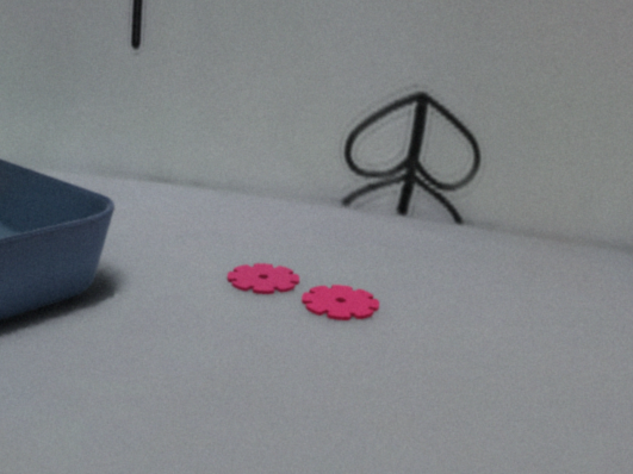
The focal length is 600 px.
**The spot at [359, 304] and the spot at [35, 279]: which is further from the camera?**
spot at [359, 304]

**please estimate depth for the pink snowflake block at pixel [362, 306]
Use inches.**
10.0

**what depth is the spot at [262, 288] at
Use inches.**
10.5

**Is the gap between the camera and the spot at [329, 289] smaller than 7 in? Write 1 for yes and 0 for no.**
0

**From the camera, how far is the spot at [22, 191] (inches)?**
12.1

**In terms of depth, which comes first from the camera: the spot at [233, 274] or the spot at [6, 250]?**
spot at [6, 250]

